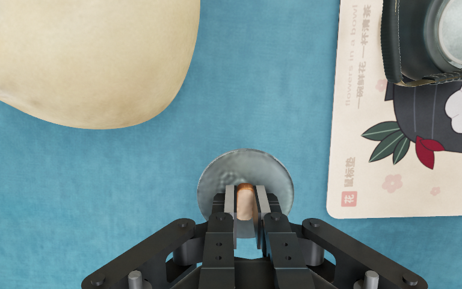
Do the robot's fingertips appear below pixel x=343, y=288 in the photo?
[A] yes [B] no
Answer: B
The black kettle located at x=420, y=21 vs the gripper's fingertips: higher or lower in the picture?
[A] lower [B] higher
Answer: B
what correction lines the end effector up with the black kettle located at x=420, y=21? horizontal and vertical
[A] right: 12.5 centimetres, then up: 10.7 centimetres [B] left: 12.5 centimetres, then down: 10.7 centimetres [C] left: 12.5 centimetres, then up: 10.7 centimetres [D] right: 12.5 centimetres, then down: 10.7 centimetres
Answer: A
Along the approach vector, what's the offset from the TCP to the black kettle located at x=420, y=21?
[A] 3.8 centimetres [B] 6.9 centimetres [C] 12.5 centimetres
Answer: B
